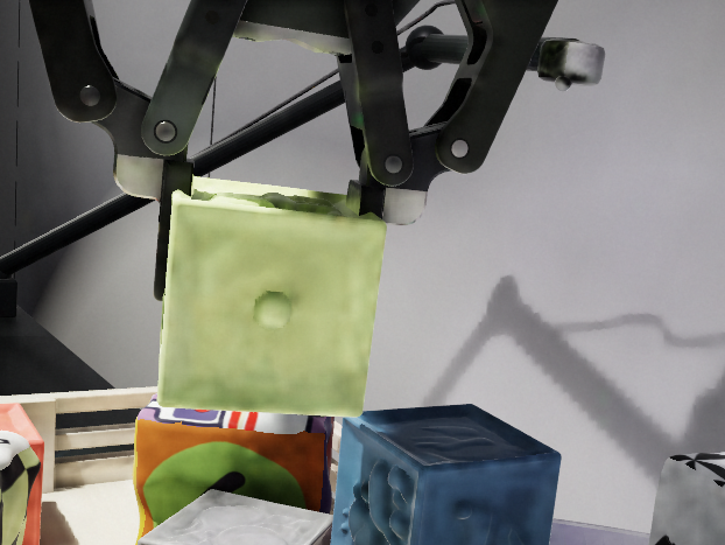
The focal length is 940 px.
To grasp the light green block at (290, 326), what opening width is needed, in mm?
Approximately 53mm
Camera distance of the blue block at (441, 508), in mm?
Approximately 289mm
